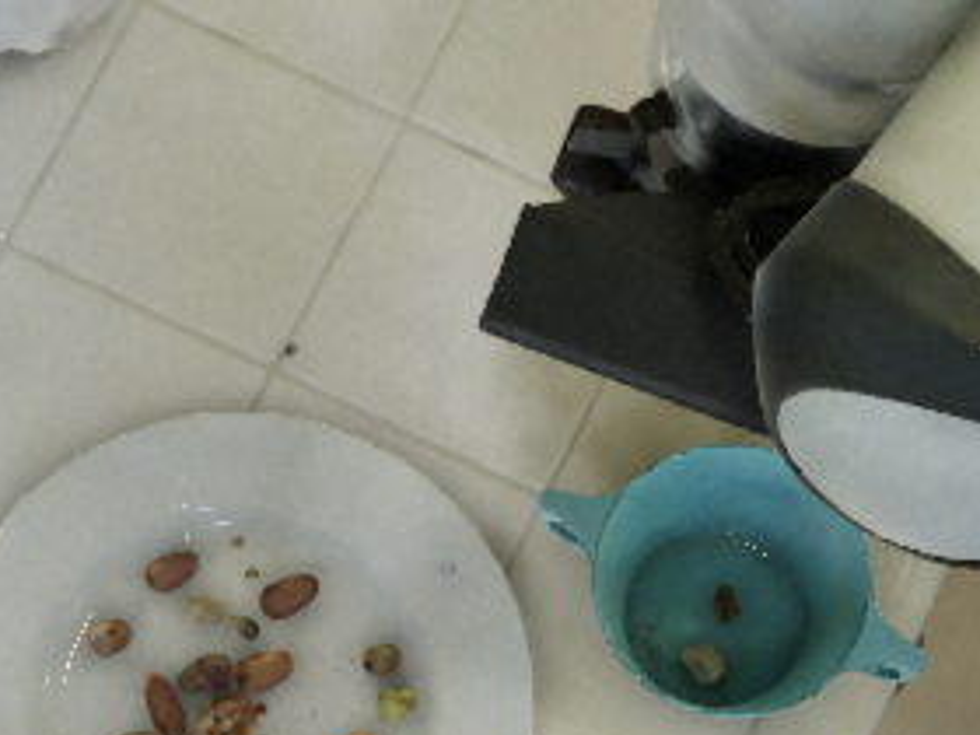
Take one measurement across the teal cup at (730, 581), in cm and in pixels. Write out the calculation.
Actual size ≈ 9.8 cm
Endpoints: (665, 459), (796, 706)
Size in the image = √((796 − 665)² + (706 − 459)²) = 280 px
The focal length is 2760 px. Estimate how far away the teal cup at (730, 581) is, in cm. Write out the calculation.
Depth = focal length × actual size ÷ size in the image = 2760 × 9.8 ÷ 280 = 96.6 cm
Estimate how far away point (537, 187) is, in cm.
104.9
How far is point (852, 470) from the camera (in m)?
0.629
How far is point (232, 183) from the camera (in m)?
1.043
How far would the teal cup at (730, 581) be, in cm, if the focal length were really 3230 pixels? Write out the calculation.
Depth = focal length × actual size ÷ size in the image = 3230 × 9.8 ÷ 280 = 113.1 cm
